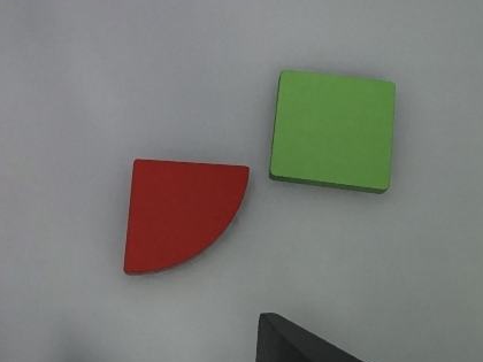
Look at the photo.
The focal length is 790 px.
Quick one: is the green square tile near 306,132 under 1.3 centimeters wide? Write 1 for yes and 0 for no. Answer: 0
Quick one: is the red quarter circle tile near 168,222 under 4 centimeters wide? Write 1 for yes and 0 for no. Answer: 1
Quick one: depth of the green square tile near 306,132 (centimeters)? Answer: It's roughly 17.1 centimeters from the lens.
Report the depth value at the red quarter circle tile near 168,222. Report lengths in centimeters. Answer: That's 16.7 centimeters.
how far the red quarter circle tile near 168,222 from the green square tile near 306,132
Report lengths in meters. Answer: Approximately 0.036 meters.
